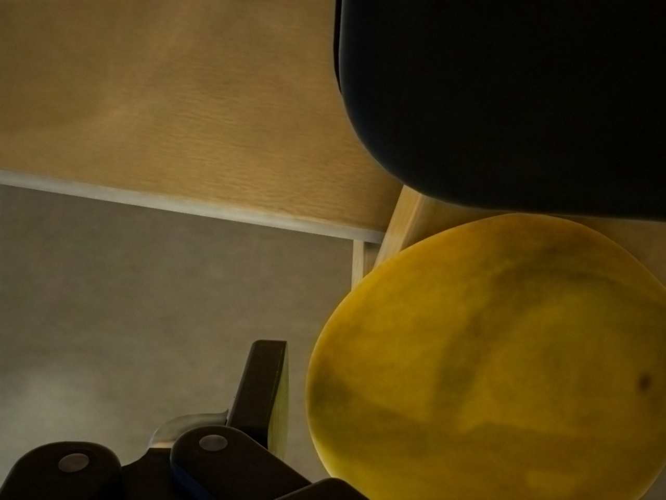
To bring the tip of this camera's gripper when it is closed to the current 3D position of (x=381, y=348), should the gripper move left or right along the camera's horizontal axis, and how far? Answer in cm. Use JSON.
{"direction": "left", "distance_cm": 2.6}

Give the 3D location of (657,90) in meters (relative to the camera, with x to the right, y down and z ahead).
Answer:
(0.038, -0.019, 0.093)

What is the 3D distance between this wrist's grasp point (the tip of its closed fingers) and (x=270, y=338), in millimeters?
186

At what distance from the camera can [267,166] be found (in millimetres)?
206

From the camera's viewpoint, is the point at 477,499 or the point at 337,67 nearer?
the point at 337,67

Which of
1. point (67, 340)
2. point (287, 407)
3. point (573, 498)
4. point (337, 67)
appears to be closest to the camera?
point (337, 67)

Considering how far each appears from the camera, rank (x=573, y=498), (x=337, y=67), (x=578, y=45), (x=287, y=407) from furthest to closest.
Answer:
(x=287, y=407), (x=573, y=498), (x=337, y=67), (x=578, y=45)

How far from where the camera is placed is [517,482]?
0.421ft

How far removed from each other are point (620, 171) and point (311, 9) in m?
0.089

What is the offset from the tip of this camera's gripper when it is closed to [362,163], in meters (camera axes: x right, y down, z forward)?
(-0.027, -0.047, 0.033)

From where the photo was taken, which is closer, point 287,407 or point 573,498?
point 573,498

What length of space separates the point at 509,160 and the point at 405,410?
0.050m

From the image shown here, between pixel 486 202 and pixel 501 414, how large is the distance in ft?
0.117

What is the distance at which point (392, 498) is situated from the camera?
143mm

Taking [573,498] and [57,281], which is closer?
[573,498]

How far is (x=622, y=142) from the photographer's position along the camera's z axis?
99mm

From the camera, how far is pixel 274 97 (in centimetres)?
18.8

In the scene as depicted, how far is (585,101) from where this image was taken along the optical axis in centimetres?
9.5

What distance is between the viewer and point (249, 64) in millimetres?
181

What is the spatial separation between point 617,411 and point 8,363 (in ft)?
0.853

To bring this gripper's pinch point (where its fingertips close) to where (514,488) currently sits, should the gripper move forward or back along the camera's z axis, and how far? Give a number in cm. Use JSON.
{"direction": "back", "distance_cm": 4.1}

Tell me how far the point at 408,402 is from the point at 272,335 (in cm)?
21.8

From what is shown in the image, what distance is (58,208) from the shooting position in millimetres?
369

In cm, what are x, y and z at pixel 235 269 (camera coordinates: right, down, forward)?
(-4.5, 0.9, 36.5)

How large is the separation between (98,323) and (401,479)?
8.92 inches

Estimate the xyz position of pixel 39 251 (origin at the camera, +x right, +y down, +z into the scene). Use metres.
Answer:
(-0.132, 0.001, 0.352)

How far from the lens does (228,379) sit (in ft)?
1.080
